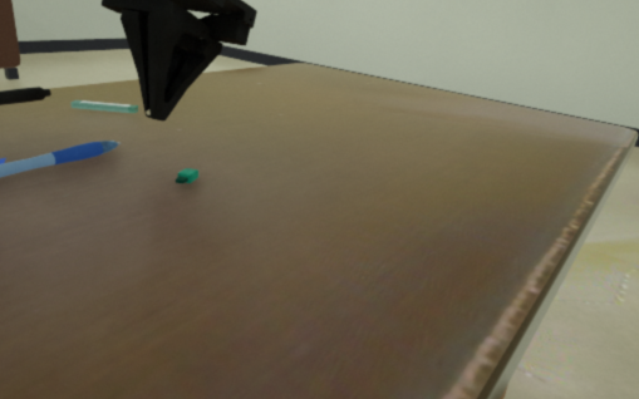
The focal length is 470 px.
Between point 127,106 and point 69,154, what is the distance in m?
0.152

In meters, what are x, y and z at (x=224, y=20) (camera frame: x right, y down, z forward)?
(-0.075, -0.139, 0.360)

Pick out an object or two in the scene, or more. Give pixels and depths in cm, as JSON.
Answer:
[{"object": "clear green lead case", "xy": [104, 107], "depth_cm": 47.5}, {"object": "black mechanical pencil", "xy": [35, 94], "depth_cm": 38.0}, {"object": "blue ballpoint pen", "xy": [78, 153], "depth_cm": 34.5}]

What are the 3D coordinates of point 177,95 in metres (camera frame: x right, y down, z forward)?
(-0.114, -0.083, 0.372)

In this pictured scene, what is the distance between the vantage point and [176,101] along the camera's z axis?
37.3 centimetres

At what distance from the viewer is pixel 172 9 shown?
322 mm

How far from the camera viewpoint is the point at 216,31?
0.362 metres

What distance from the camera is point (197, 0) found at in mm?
353

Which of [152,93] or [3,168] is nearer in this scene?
[3,168]

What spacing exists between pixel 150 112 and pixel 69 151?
2.52 inches

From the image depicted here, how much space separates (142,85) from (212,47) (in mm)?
63

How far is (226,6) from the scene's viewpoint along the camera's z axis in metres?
0.351

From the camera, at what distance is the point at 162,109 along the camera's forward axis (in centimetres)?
36.4

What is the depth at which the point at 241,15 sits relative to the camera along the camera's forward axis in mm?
353

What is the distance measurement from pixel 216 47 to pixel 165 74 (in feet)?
0.166

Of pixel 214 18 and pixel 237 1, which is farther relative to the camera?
pixel 214 18

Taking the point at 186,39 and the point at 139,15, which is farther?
the point at 186,39

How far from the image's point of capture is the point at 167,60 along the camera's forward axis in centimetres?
34.2
